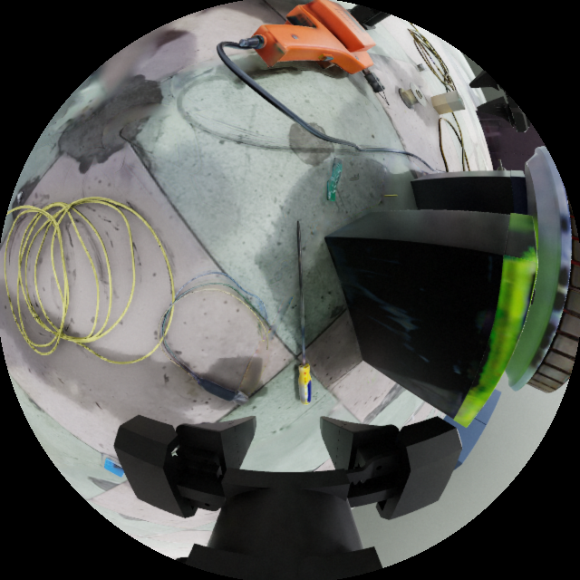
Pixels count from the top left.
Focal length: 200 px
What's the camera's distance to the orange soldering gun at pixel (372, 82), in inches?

approximately 5 inches

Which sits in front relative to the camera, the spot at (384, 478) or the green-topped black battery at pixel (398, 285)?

the spot at (384, 478)

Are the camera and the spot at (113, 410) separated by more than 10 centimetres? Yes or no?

yes

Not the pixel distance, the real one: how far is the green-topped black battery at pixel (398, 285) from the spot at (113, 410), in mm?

approximately 288 millimetres

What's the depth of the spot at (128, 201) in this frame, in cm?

approximately 10 centimetres

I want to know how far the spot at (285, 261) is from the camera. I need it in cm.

approximately 17 centimetres

